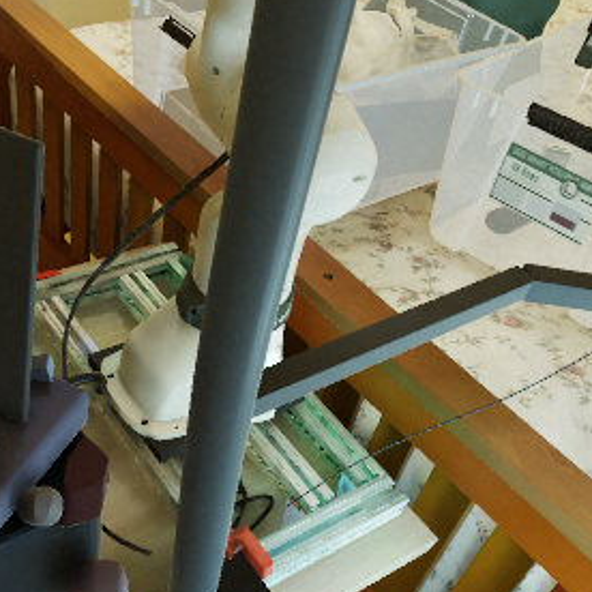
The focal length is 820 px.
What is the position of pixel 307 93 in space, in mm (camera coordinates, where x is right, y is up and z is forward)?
(4, 82, 354)

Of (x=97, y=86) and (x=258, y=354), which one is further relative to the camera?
(x=97, y=86)

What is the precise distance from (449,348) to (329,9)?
84.9 centimetres

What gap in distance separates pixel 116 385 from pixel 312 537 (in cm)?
28.3

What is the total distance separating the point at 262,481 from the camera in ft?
3.047

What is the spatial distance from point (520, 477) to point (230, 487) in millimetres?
418

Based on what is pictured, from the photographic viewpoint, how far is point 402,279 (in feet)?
4.120

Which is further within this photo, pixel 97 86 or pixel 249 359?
pixel 97 86

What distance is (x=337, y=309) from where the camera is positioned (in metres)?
0.984

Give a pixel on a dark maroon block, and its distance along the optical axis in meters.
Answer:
(91, 470), 0.644 meters

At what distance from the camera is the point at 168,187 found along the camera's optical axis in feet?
3.900

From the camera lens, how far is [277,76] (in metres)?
0.353

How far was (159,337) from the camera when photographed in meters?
0.891

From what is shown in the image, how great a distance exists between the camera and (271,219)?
39.3 centimetres

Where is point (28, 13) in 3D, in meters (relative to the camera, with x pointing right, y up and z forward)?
(-0.457, 0.474, 1.419)

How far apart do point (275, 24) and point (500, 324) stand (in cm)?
93.2

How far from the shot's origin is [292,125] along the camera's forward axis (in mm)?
363
